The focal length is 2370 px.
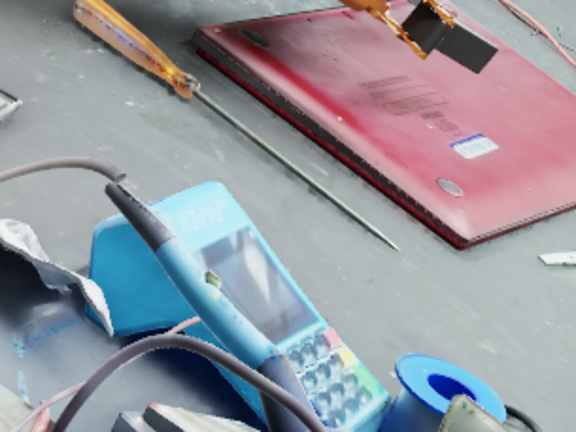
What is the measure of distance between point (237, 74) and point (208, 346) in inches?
22.11

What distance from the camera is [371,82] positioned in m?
1.540

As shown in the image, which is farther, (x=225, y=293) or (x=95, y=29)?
(x=95, y=29)

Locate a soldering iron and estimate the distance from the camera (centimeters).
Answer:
(210, 306), 102.7 centimeters

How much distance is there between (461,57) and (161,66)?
212 millimetres

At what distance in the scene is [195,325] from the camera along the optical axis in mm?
1113

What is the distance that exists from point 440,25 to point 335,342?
363 millimetres

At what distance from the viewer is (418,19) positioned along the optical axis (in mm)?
1477

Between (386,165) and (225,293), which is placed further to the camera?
(386,165)

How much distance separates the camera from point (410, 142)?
1.484 meters

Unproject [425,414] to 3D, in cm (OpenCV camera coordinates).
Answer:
(6.7, 9.6, 115.1)

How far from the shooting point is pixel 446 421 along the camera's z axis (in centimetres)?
109.0

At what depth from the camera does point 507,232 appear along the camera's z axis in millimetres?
1472

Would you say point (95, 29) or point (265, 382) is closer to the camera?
point (265, 382)

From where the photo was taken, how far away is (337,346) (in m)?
1.155

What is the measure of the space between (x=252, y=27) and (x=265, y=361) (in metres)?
0.528

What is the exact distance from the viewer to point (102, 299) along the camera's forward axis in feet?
3.531

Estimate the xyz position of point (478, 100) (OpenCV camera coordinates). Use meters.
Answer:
(0.130, -0.078, 1.610)
